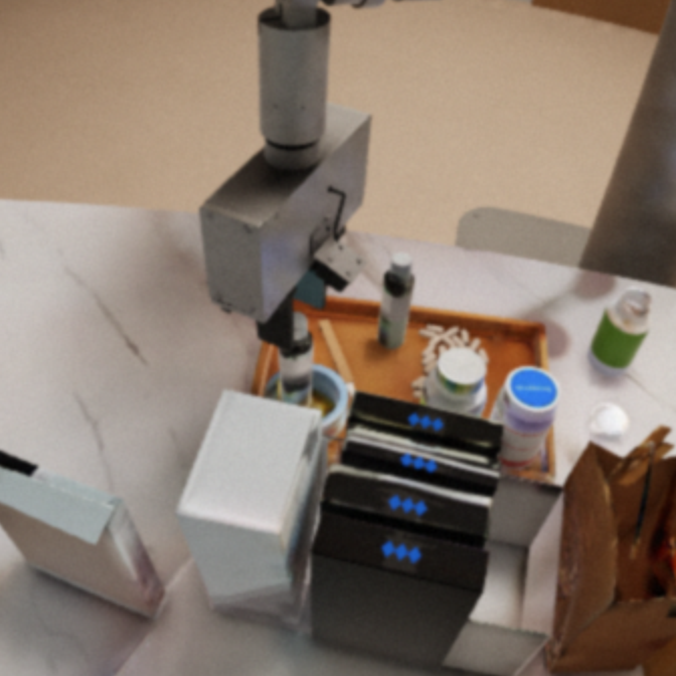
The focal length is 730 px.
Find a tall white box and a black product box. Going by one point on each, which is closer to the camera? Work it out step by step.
Tall white box: pixel (254, 526), depth ≈ 41.1 cm
Black product box: pixel (369, 612), depth ≈ 48.0 cm
Comparison: 41.1 < 48.0
Closer to the camera: tall white box
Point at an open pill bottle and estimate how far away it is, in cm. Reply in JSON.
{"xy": [618, 330], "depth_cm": 68.2}
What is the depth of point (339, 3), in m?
0.351
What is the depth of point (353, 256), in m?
0.509
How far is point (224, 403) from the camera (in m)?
0.456
